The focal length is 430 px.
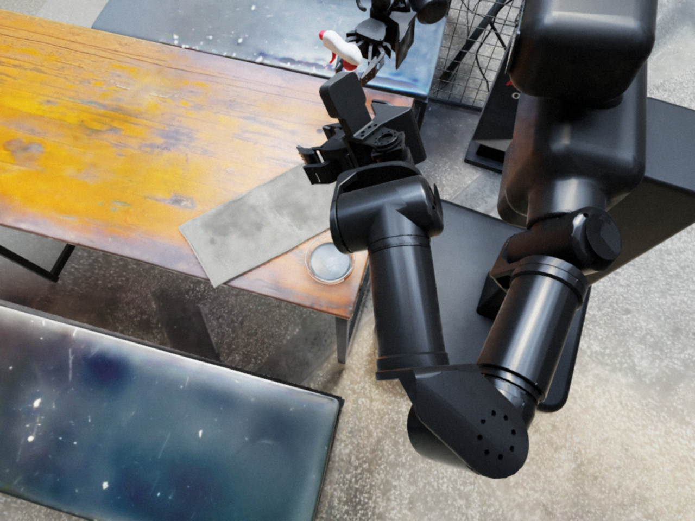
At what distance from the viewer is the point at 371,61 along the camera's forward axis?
94.6 cm

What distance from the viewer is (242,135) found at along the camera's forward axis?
107.4 centimetres

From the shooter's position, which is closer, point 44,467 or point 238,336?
point 44,467

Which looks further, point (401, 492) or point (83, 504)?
point (401, 492)

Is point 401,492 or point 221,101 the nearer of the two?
point 221,101

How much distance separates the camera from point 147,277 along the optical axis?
5.557 ft

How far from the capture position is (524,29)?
0.520 metres

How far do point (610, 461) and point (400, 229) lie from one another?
4.846 ft

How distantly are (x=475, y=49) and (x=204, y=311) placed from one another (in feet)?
5.945

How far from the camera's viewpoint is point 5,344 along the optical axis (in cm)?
110.7

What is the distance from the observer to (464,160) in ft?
6.188

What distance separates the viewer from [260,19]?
154.6 centimetres

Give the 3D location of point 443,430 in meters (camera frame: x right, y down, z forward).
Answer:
(0.088, 0.156, 0.392)

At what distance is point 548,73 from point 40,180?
110.0 centimetres

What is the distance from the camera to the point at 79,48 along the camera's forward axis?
1.181 meters

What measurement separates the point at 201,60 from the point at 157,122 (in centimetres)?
22.7

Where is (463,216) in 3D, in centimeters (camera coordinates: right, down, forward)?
(40.5, -15.5, 149.6)

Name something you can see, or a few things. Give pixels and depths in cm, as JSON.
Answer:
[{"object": "black wire mesh fence", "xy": [472, 107], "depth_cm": 197.2}, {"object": "clear round ashtray", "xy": [320, 268], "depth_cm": 93.5}, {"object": "grey cloth", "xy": [243, 224], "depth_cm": 97.6}]
